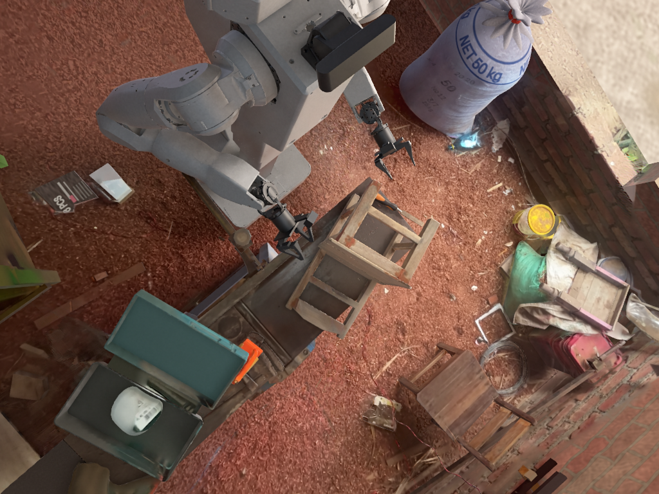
<question>depth from camera for the filled sack near 441,101
Round it.</question>
<answer>2.3 m.</answer>
<question>For the teal toolbox near 163,336 and the pink edged furniture near 592,294, whose distance to the camera is larger?</question>
<answer>The pink edged furniture.</answer>
<question>How far does the teal toolbox near 163,336 sit from the light brown wooden chair near 352,255? Round it.</question>
<answer>0.7 m.</answer>
